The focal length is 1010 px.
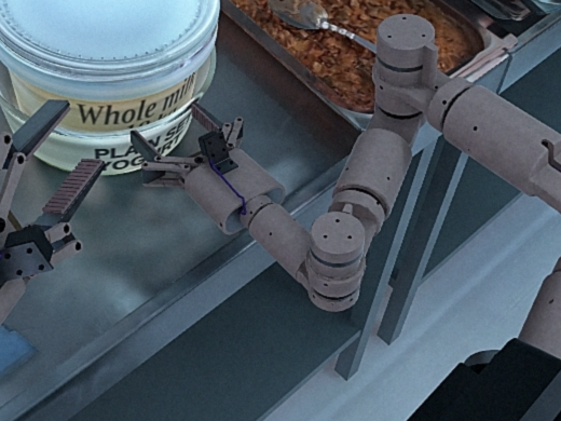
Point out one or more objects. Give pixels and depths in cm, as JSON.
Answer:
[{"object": "steel serving spoon", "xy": [311, 21], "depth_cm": 151.9}]

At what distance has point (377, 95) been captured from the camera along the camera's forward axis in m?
1.192

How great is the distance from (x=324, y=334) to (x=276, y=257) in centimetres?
95.9

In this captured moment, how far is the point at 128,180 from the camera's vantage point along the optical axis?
4.395 feet

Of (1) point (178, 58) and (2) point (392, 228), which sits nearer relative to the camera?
(1) point (178, 58)

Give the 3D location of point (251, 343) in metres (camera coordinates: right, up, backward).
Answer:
(-0.056, -0.263, -2.022)

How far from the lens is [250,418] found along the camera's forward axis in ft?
6.305

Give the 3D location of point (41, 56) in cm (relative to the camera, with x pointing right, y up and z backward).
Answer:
(-27.1, 17.5, -115.1)

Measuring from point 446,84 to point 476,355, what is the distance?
12.50 inches

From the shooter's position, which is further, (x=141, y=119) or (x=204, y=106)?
(x=204, y=106)

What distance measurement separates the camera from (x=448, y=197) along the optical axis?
1906 millimetres

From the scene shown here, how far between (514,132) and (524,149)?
0.078 ft

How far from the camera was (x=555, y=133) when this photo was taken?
1.053 metres

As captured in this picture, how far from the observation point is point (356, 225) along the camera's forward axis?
1.033 meters

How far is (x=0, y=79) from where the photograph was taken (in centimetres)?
136.6

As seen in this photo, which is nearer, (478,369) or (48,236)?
(48,236)

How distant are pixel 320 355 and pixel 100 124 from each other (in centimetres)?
91.8

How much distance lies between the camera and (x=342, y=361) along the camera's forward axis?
86.60 inches
